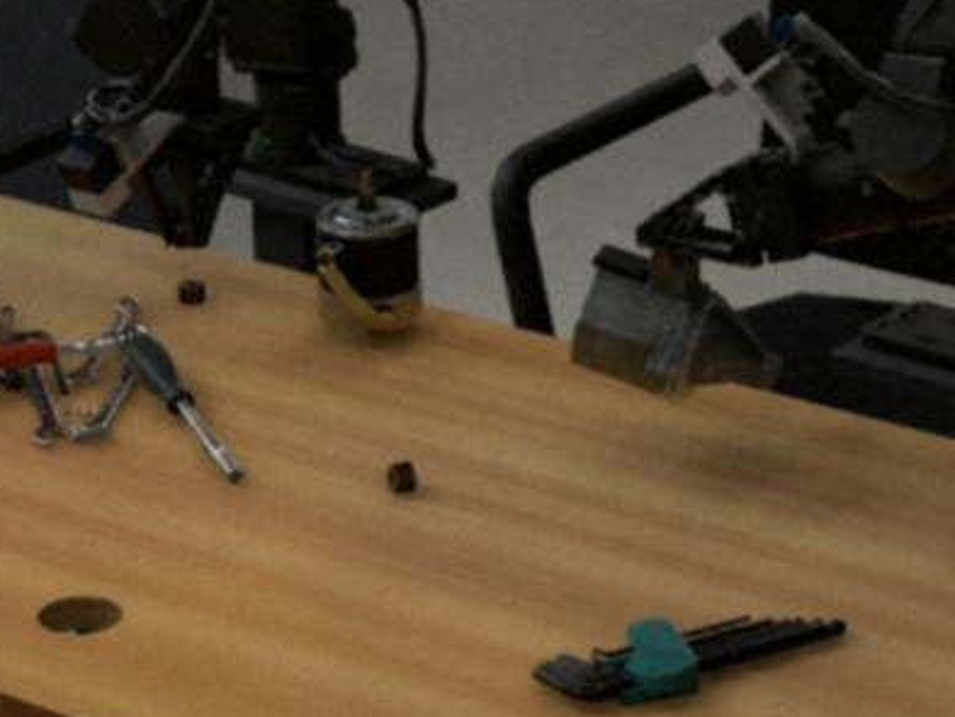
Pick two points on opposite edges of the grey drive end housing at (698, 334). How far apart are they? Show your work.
True span ≈ 12.6 cm
Opposite edges: (585, 291), (782, 366)
Span in pixels = sqrt((782 - 585)^2 + (366 - 291)^2) = 211 px
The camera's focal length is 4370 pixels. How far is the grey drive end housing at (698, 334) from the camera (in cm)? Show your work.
Depth = focal length * true span / span in pixels = 4370 * 12.6 / 211 = 261.0 cm
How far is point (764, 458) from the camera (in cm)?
269.4
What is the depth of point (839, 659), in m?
2.433
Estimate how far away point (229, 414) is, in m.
2.805
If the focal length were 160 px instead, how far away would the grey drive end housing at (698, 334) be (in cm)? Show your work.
Depth = focal length * true span / span in pixels = 160 * 12.6 / 211 = 9.6 cm
